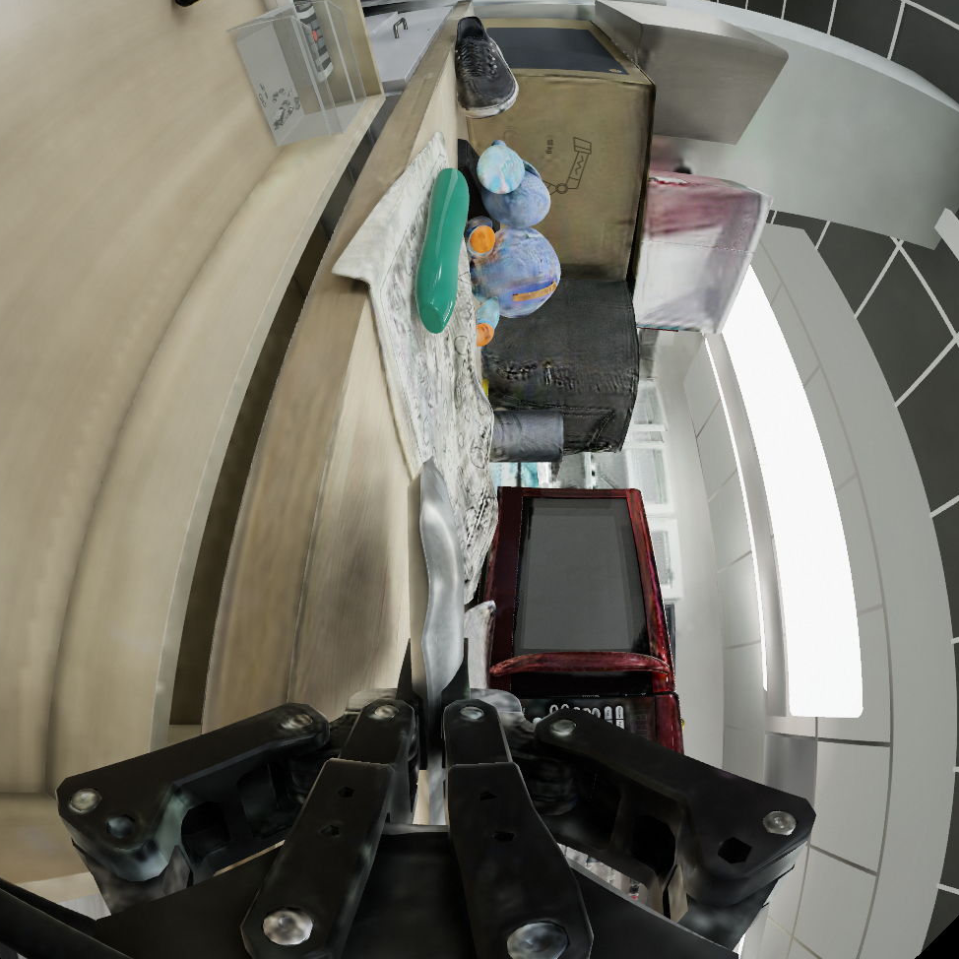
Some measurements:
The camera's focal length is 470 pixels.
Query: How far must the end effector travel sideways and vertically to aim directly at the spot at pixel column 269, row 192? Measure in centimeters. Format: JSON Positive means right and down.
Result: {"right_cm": -15.6, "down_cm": -27.5}
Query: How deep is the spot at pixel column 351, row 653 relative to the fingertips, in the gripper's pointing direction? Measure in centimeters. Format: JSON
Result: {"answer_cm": 8.3}
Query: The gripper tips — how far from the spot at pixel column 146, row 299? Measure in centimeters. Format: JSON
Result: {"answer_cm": 27.6}
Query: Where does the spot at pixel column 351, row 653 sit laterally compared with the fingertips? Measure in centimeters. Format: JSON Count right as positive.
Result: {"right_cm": -4.7}
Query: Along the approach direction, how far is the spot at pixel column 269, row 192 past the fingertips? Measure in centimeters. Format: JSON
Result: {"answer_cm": 22.3}
